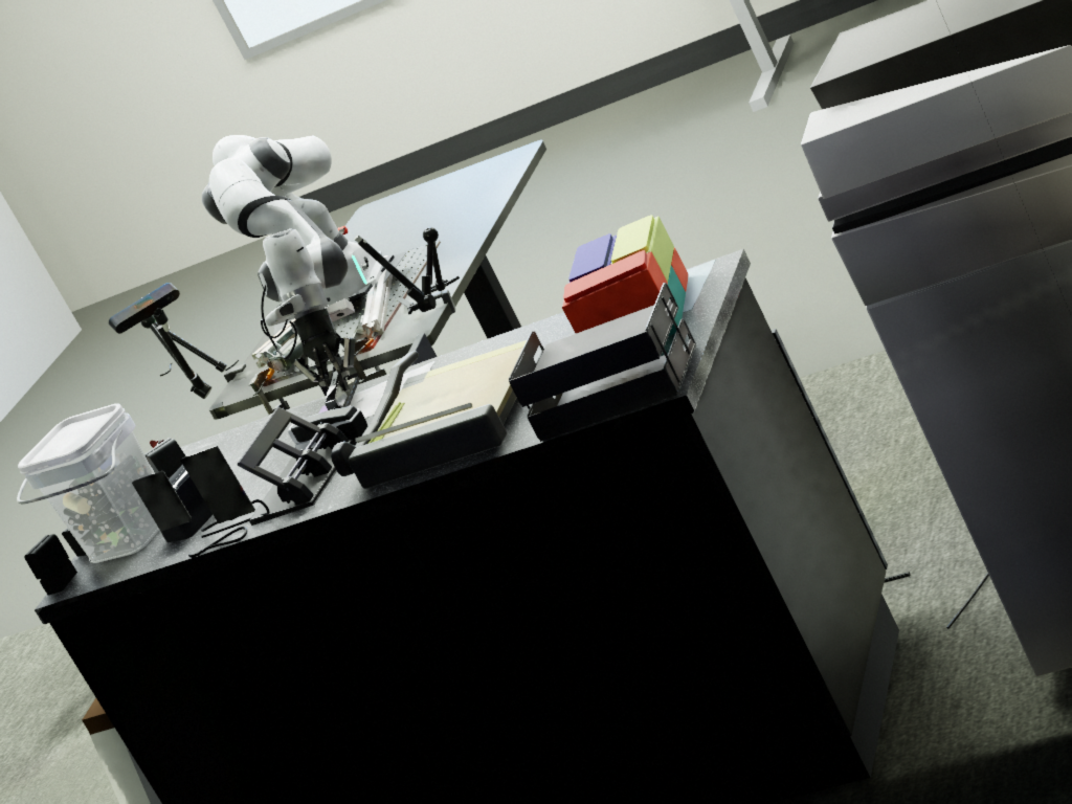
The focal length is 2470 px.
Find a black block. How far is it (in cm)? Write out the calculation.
Position in the image: (47, 545)
Edges: (31, 571), (60, 543)
Size in the image = sqrt((60 - 31)**2 + (571 - 543)**2) = 40 px
Real size ~ 7.9 cm
Distance = focal length * real size / size in the image = 2470 * 7.9 / 40 = 487.8 cm
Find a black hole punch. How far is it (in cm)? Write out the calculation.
Position in the image: (315, 472)
Edges: (249, 446), (321, 494)
Size in the image = sqrt((321 - 249)**2 + (494 - 446)**2) = 87 px
Real size ~ 16.8 cm
Distance = focal length * real size / size in the image = 2470 * 16.8 / 87 = 477.0 cm
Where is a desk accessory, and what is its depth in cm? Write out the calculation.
Position in the image: (657, 377)
Edges: (515, 395), (690, 331)
Size in the image = sqrt((690 - 515)**2 + (395 - 331)**2) = 186 px
Real size ~ 34.2 cm
Distance = focal length * real size / size in the image = 2470 * 34.2 / 186 = 454.2 cm
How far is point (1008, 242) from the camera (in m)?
4.173
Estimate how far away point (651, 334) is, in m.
4.300
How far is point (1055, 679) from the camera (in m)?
4.618
